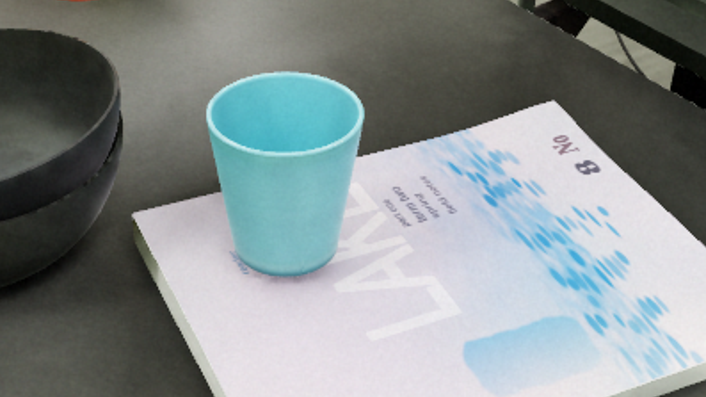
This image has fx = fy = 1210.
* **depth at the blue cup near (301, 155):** 567 millimeters
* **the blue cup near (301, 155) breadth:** 66 millimeters
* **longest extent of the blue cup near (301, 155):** 105 millimeters
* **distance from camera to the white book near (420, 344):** 587 millimeters
